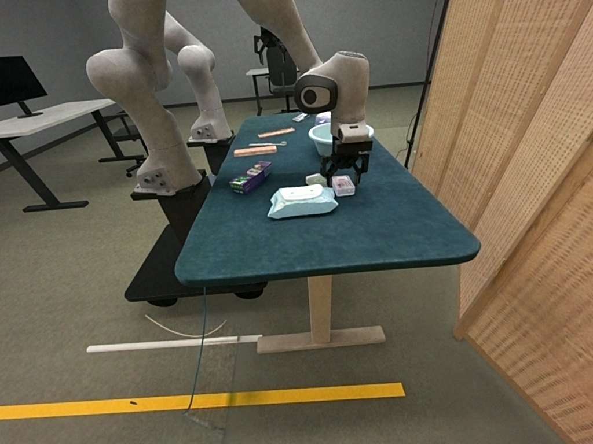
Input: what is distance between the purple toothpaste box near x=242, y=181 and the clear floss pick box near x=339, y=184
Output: 0.310m
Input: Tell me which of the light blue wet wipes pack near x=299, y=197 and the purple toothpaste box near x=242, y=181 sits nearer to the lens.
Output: the light blue wet wipes pack
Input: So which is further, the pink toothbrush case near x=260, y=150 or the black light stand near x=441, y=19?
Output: the black light stand
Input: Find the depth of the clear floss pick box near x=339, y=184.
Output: 0.723m
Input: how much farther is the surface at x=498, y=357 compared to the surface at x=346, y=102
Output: 0.349m
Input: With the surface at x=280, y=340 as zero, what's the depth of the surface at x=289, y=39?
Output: -0.512m
